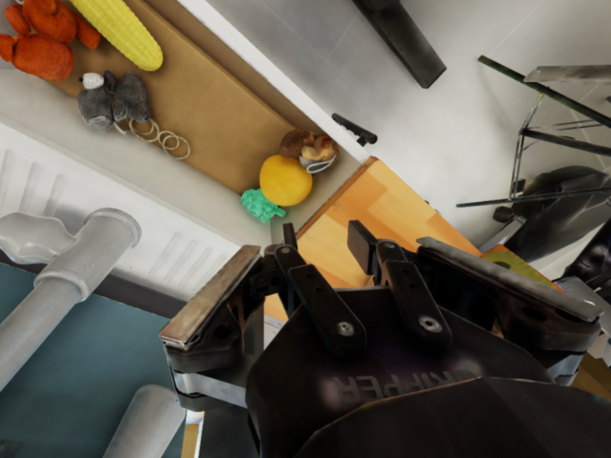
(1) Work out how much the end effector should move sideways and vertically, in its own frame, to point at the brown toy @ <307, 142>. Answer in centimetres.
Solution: right: 0.4; up: 5.6
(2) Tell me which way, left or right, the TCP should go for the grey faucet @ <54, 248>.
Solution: left
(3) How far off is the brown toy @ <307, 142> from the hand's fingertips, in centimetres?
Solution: 12.3
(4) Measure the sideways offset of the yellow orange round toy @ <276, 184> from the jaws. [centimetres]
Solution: left: 3.0
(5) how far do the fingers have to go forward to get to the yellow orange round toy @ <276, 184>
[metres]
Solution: 0.107
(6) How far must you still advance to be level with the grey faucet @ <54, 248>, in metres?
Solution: 0.008
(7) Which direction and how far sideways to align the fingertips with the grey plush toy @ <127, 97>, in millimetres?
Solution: left: 185
